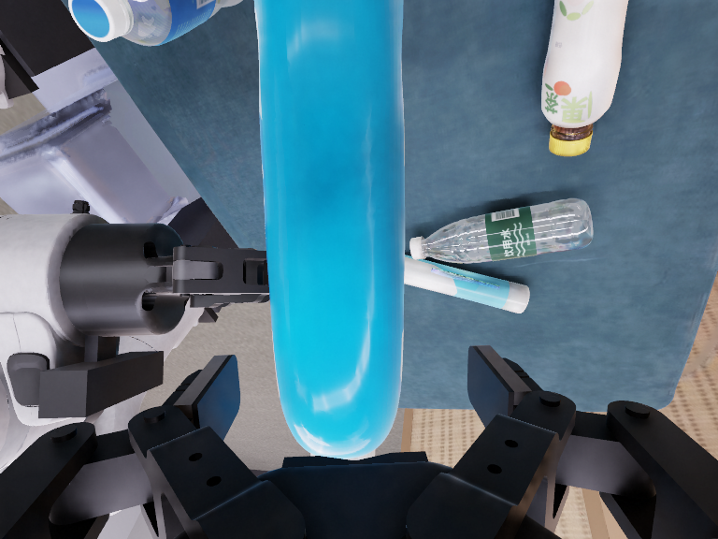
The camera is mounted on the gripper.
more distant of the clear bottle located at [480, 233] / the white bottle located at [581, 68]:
The clear bottle.
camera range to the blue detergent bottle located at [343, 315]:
14.7cm.
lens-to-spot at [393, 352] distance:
16.0cm.
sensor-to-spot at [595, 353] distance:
70.9cm.
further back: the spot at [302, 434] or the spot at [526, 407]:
The spot at [302, 434].
